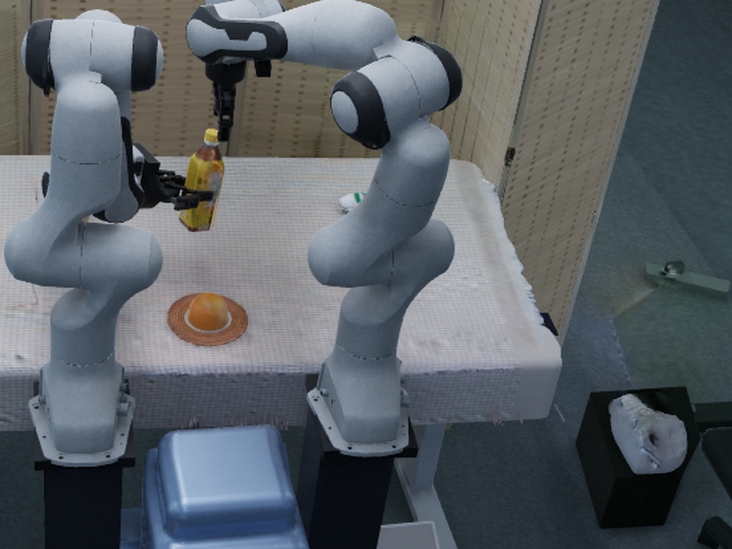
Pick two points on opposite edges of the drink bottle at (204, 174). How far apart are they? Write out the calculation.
Real size ≈ 18.7 cm
Opposite edges: (194, 231), (211, 141)
Size in pixels = √((211 - 194)² + (231 - 141)²) = 92 px
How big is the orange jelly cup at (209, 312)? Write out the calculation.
Real size ≈ 8.4 cm
Opposite edges: (185, 312), (229, 312)
Size in pixels = 229 - 185 = 44 px
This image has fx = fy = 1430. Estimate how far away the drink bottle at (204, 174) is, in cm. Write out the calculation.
Distance from the camera = focal length × real size / size in pixels = 1430 × 18.7 / 92 = 290.7 cm
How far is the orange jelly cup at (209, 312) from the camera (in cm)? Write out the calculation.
Distance from the camera = focal length × real size / size in pixels = 1430 × 8.4 / 44 = 273.0 cm
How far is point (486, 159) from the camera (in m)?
3.334
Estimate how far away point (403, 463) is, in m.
3.575
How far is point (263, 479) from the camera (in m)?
2.446
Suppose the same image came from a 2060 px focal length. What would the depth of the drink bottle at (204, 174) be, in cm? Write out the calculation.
Distance from the camera = focal length × real size / size in pixels = 2060 × 18.7 / 92 = 418.7 cm
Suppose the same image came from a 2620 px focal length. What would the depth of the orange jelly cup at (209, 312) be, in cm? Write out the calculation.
Distance from the camera = focal length × real size / size in pixels = 2620 × 8.4 / 44 = 500.2 cm
